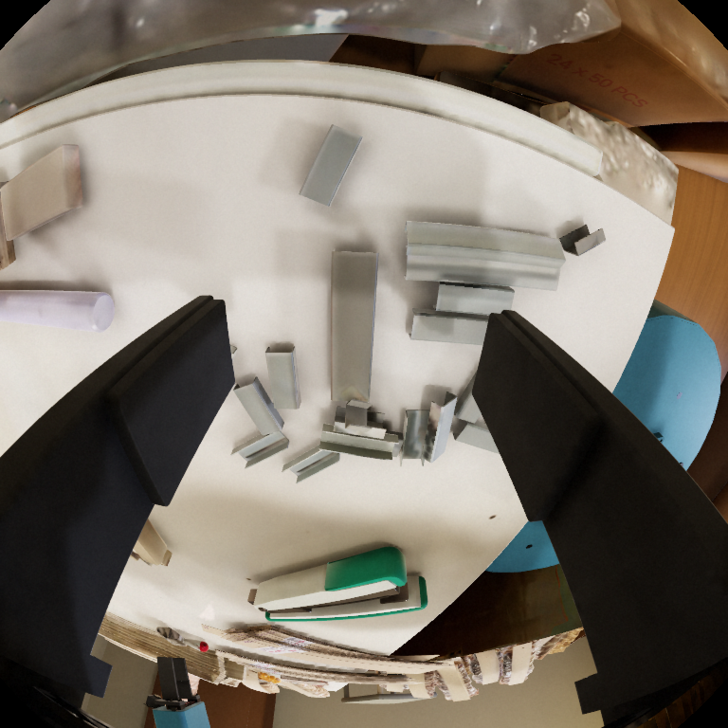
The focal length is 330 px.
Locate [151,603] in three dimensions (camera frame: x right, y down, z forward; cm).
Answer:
(-26.4, 29.7, 27.4)

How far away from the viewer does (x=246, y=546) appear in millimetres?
173

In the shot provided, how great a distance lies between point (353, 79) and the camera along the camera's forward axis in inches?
2.93

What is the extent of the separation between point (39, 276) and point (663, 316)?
525 mm

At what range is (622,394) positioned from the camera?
12.76 inches

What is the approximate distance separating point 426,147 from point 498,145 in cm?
2.2

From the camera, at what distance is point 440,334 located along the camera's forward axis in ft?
0.33

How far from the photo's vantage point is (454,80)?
34.9 centimetres

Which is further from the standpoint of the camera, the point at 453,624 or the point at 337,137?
the point at 453,624

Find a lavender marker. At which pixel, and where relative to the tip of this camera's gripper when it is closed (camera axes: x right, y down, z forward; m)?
(74, 307), offset (-0.101, -0.016, 0.009)

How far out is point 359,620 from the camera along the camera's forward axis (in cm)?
23.8

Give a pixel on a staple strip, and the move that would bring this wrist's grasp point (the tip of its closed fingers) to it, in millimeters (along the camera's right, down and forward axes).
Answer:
(345, 302), offset (-3, -14, 19)

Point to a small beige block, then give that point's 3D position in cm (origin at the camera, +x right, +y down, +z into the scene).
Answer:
(27,203), at (-12.8, -6.1, 6.8)

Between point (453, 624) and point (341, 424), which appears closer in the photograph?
point (341, 424)

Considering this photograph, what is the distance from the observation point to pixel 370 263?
8.9cm

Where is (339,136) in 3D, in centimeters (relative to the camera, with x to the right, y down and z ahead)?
(-0.6, -6.0, 7.3)

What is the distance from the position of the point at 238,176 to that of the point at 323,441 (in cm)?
9.5

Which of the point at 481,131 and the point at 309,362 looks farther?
the point at 309,362

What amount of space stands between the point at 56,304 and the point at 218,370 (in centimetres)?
8.7

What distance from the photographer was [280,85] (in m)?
0.07
